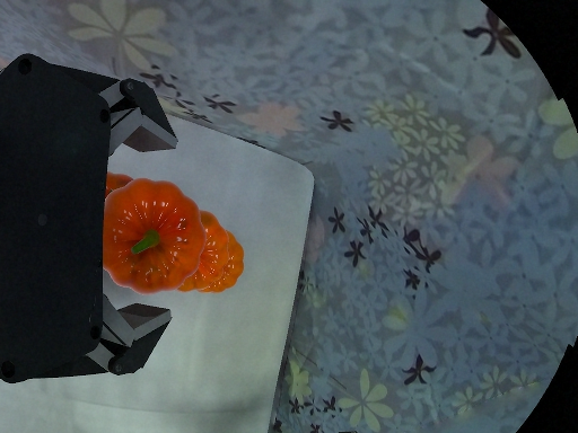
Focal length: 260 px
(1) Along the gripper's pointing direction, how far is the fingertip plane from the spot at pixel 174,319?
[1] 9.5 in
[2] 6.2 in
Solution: 2
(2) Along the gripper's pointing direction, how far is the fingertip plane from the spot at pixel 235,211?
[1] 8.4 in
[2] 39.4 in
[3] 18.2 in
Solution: 1
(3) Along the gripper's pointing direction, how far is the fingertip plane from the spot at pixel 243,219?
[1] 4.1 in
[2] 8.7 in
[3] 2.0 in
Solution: 2
